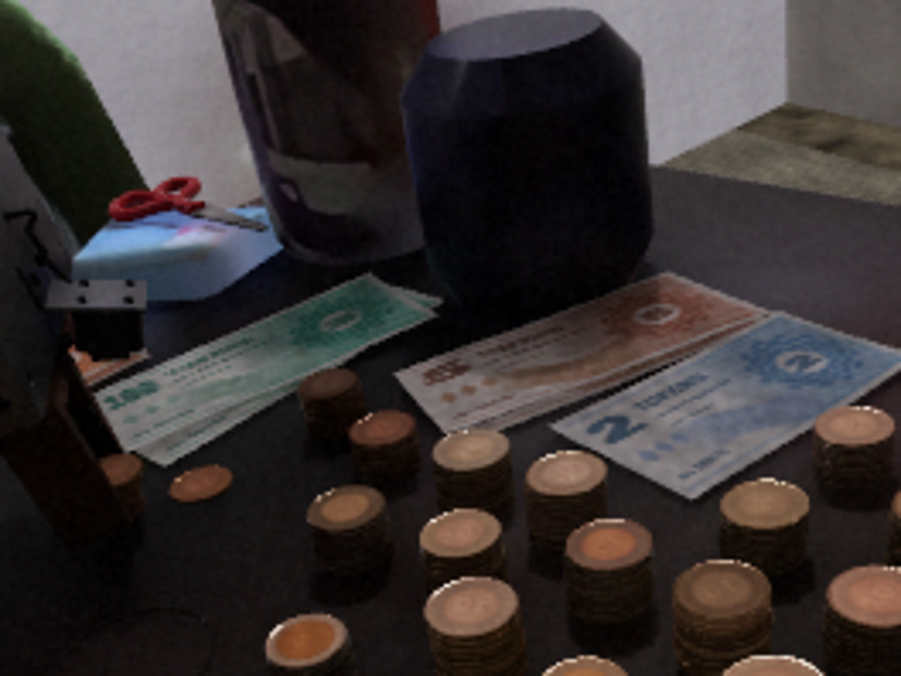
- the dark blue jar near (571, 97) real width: 0.107 m
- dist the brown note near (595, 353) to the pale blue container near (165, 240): 0.285 m
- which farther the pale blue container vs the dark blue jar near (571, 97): the pale blue container
